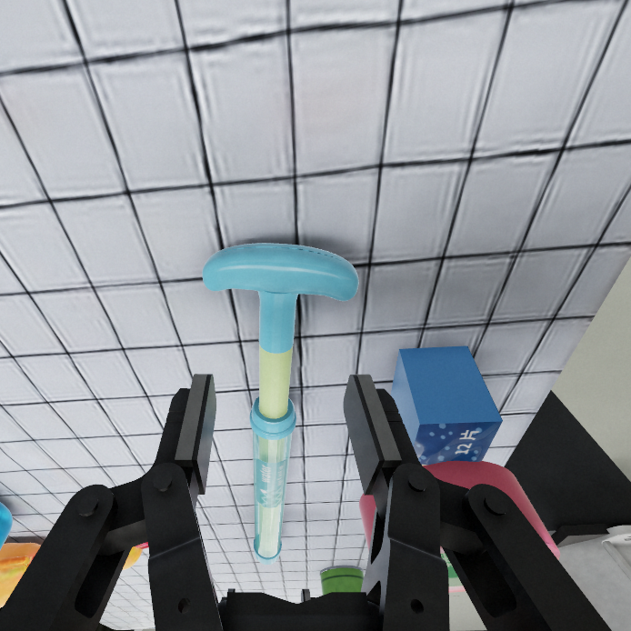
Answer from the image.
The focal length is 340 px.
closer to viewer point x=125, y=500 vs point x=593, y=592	point x=125, y=500
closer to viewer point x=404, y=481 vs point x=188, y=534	point x=188, y=534
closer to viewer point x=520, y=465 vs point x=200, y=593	point x=200, y=593
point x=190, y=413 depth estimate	10.3 cm
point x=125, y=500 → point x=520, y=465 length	60.6 cm
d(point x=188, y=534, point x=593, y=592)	59.0 cm
